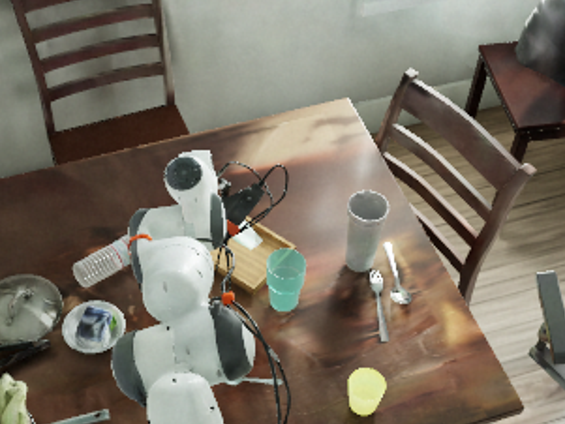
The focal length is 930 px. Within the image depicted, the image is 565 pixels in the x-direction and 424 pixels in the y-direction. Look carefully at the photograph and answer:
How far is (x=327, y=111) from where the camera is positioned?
2.54 m

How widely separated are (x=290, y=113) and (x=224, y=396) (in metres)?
0.88

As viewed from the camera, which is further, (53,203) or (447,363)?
(53,203)

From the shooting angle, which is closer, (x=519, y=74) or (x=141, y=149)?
(x=141, y=149)

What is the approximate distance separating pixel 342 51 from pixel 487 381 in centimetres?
153.0

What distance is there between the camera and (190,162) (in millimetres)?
1710

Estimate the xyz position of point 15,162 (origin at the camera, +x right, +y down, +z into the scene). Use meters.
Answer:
(-0.891, -0.166, 3.110)

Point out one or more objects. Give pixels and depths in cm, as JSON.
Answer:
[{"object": "chair", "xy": [104, 130], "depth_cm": 287.7}, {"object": "green cloth", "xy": [6, 415], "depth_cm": 180.2}, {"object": "teal cup", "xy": [290, 272], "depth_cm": 210.6}, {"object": "pot lid", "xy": [19, 304], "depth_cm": 208.5}]

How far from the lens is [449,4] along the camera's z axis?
3222 mm

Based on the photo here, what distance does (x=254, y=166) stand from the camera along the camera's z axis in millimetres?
2404

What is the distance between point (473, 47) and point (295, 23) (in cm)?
73.7

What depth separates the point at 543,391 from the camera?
2861mm

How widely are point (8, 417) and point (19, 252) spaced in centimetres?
50.7

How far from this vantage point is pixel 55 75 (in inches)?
114.23

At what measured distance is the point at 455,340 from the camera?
2.08 meters

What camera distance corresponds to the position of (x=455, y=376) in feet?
6.63

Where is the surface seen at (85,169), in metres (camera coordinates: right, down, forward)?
(-0.502, -0.107, 2.374)

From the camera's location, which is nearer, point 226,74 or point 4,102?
point 4,102
